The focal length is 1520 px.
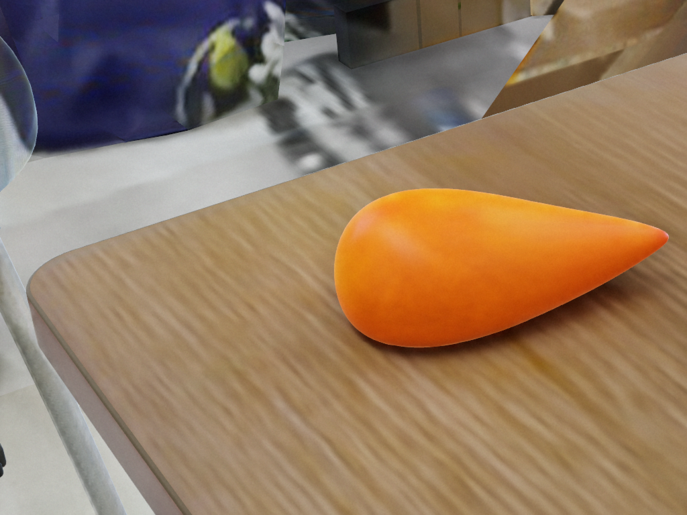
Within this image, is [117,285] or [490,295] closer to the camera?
[490,295]

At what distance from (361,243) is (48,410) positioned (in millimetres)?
803

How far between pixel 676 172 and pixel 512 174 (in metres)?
0.043

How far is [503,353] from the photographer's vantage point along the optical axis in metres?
0.332

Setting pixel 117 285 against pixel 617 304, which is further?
pixel 117 285

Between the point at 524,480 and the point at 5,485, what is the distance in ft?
4.036

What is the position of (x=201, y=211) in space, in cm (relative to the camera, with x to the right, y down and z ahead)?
(-3.7, -1.2, 40.1)

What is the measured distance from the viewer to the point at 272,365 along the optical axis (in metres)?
0.336

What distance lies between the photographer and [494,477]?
11.66 inches

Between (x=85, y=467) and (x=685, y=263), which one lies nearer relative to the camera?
(x=685, y=263)

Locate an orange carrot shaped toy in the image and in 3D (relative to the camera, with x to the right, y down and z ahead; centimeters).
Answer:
(438, 281), at (2.0, 0.5, 32.7)

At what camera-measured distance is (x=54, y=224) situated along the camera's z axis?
6.248 feet

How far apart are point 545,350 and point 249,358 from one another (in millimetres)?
65

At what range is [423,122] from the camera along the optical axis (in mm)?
2062

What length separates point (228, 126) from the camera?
2.106m

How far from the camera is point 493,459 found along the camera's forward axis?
11.85 inches

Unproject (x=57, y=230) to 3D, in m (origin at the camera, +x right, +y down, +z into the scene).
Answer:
(-0.355, -0.034, 1.890)

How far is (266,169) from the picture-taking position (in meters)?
1.981
